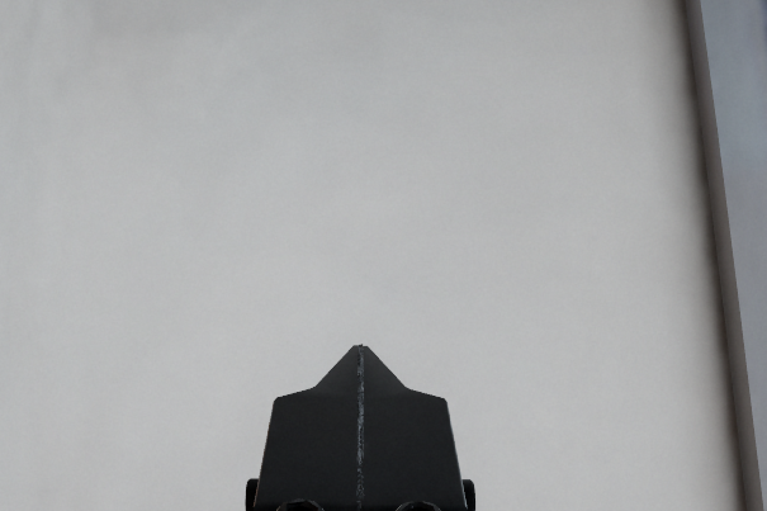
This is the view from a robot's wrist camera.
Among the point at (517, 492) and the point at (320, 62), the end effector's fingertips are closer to the point at (517, 492).
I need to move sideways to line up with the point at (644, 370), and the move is 88 mm to the right.
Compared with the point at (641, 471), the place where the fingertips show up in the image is higher.
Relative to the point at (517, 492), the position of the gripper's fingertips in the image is higher.
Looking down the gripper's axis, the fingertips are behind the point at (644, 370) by 109 mm.
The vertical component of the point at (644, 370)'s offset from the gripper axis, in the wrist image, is 57 mm down.
